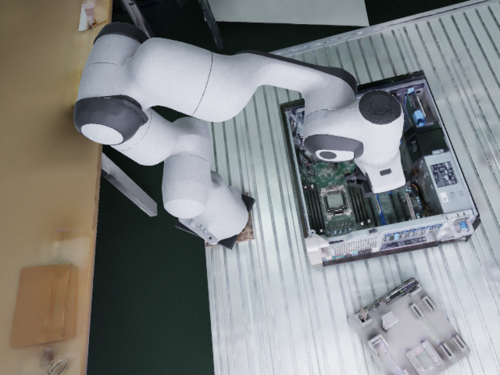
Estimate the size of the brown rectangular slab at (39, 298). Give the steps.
Real size ≈ 25.9 cm
Edge pixels: (35, 343), (43, 265)
Size in the image = sqrt((43 - 35)^2 + (343 - 265)^2) = 78 px
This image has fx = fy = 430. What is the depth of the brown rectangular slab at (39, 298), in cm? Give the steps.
Distance from the camera = focal length * real size / size in the image = 430 * 25.9 / 78 = 142.8 cm
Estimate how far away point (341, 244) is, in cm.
109.5
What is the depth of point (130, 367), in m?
2.06
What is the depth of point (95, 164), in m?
1.66
